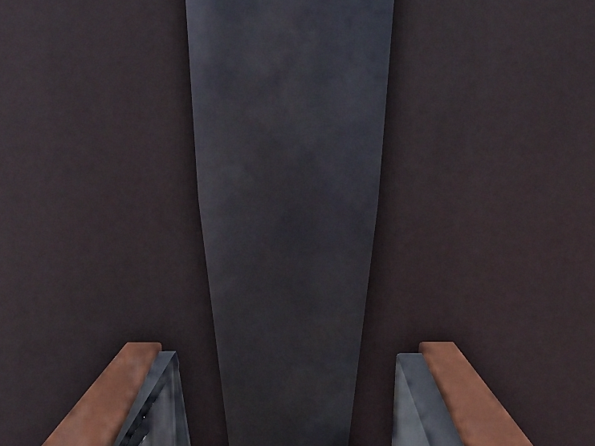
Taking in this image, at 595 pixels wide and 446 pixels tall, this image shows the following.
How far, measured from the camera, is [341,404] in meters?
0.065

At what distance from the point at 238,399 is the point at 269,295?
13 millimetres

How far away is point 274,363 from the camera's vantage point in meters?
0.064

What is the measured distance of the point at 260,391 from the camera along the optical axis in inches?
2.57

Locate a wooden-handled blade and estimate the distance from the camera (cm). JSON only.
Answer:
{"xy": [303, 31], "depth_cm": 5.7}

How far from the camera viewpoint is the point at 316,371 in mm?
64

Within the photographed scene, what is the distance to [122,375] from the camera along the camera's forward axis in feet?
0.201

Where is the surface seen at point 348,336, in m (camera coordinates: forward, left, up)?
(0.063, -0.006, -0.013)

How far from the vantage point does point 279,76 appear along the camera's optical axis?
0.058 metres

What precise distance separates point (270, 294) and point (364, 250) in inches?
0.45

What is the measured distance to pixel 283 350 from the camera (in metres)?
0.064

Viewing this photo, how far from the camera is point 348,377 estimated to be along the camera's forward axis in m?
0.064

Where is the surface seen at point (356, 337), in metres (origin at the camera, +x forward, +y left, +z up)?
(0.063, -0.007, -0.013)
